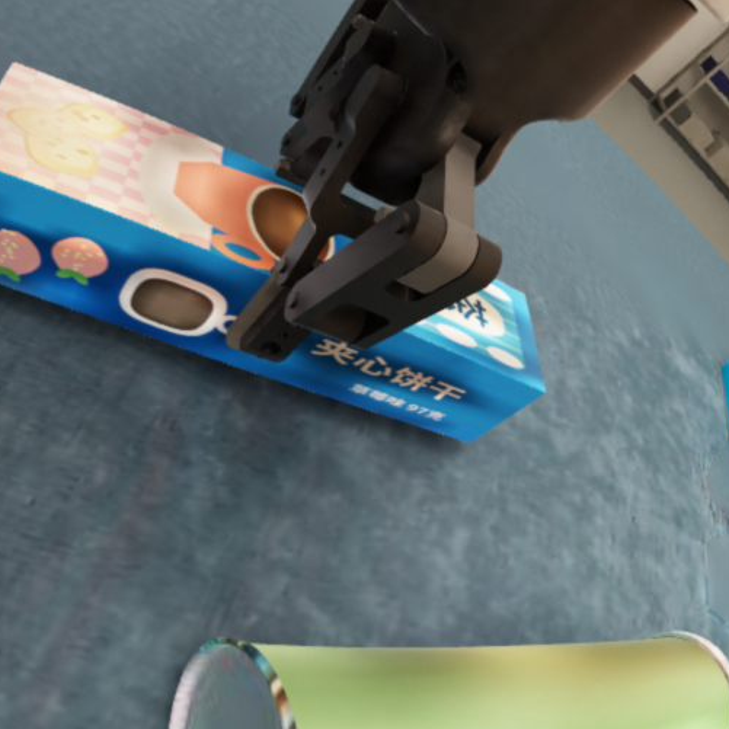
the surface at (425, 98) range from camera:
16 cm
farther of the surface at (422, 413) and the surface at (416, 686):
The surface at (422, 413)
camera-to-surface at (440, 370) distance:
26 cm
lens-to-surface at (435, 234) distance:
15 cm
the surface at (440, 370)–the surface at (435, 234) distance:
11 cm
